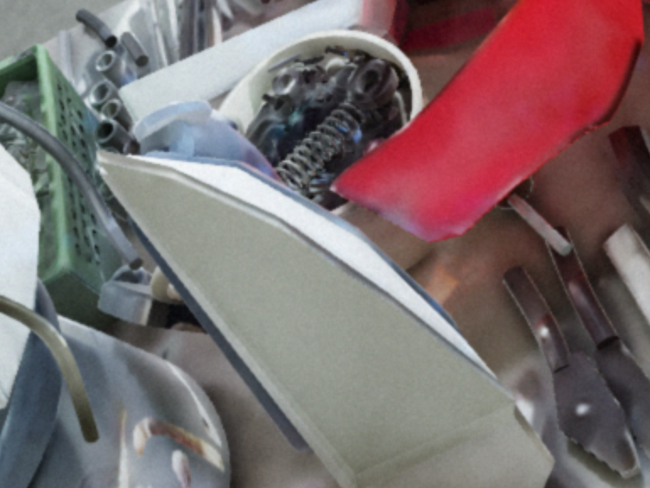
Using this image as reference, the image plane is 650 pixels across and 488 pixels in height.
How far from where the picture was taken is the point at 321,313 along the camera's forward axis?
1.766ft

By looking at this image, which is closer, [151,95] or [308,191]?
[308,191]

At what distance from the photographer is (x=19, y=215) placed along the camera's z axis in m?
0.638

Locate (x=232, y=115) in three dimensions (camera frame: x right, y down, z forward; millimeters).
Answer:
(-47, -65, 764)

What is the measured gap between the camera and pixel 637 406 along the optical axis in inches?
26.21

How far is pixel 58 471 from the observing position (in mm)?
638

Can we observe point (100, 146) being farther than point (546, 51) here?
Yes

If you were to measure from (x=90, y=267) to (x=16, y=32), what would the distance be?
1090 mm

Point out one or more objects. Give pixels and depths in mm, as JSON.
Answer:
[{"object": "red fan blade", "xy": [536, 90], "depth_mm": 682}, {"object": "snips", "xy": [590, 412], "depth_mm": 668}]

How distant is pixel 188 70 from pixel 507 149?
190mm

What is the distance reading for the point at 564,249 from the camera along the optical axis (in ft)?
2.303

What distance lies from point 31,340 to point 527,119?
0.237 m

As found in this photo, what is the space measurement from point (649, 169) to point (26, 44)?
1.244m

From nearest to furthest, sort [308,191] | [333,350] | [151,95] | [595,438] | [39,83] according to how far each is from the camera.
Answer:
[333,350] < [595,438] < [308,191] < [151,95] < [39,83]

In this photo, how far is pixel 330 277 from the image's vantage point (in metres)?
0.527

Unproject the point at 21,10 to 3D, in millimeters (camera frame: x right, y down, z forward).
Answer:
(-371, -284, 1844)

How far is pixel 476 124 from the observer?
679mm

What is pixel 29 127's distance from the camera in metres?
0.547
